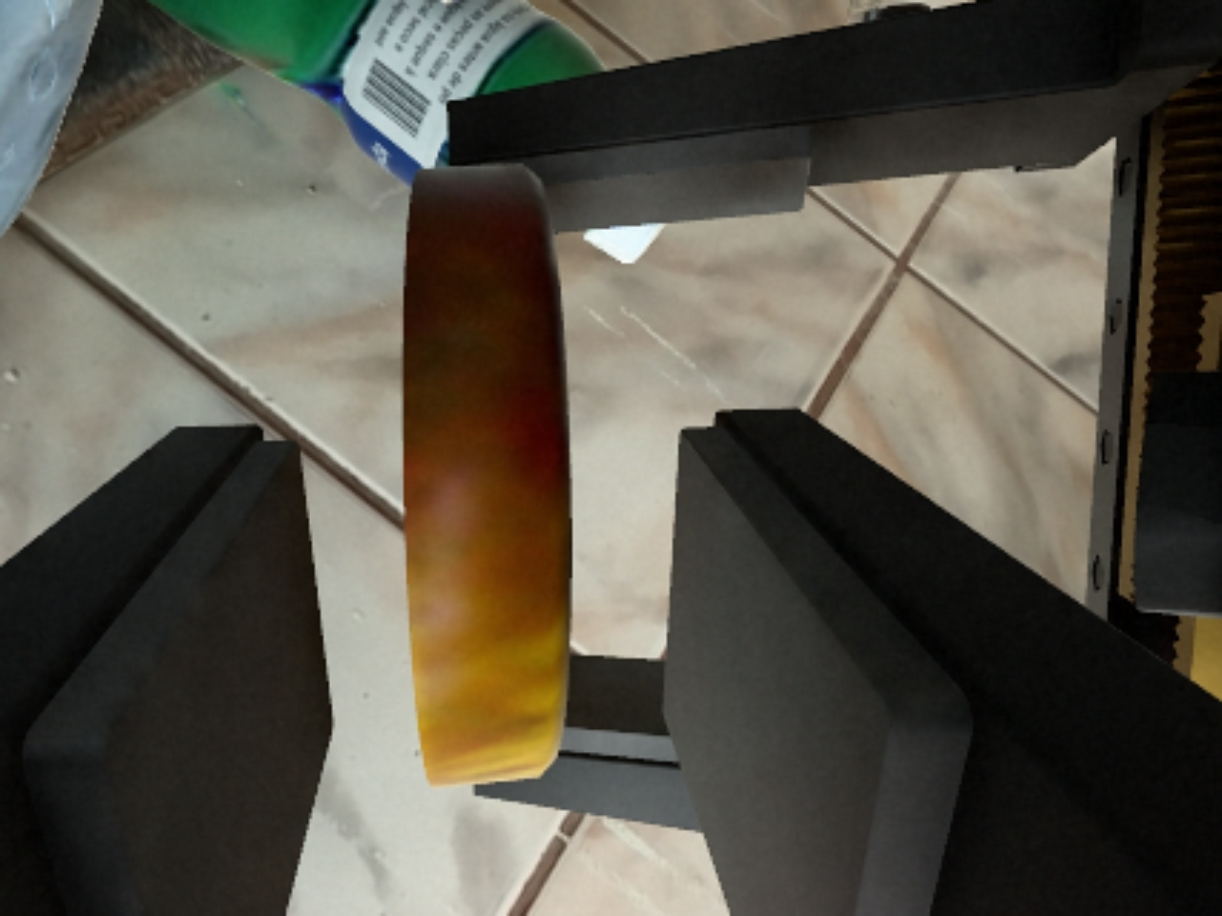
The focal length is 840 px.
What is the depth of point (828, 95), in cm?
7.9
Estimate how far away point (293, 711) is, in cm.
5.9
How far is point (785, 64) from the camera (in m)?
0.08
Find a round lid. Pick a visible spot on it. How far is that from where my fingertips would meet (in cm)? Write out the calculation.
Where the fingertips would meet: pixel (494, 586), depth ≈ 6.9 cm
Round lid: pixel (465, 287), depth ≈ 5.8 cm
Forward = object depth − fingertip depth = 5.8 − 6.9 = -1.1 cm
Right of the fingertips ≈ -0.2 cm
Down from the fingertips ≈ -2.2 cm
Straight-line distance = √(forward² + right² + down²) = √((-1.1)² + (-0.2)² + (-2.2)²) = 2.5 cm
